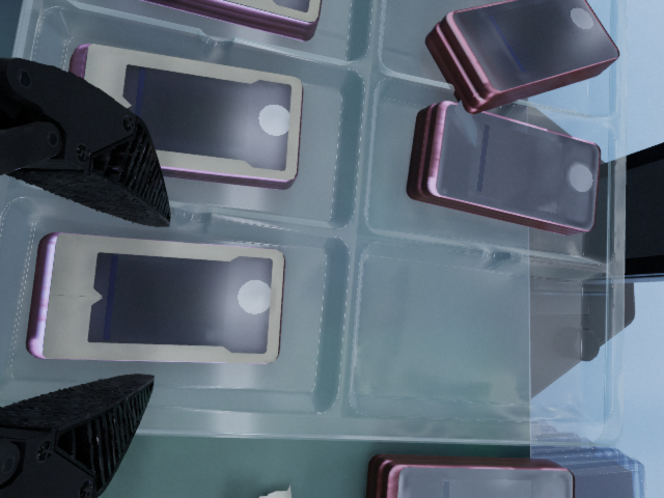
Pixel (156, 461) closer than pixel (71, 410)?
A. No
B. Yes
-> A
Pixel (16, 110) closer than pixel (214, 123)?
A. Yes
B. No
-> A
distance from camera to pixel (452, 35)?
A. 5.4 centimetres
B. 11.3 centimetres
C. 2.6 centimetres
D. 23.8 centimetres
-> D
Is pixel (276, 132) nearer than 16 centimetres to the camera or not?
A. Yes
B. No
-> B
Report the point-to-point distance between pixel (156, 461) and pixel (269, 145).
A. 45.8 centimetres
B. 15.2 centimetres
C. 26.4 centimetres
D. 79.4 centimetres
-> B
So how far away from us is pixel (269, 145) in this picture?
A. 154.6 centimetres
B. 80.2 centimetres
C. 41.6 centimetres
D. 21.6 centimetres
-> D
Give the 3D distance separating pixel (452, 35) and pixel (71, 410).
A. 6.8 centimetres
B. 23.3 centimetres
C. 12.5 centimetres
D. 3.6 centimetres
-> B
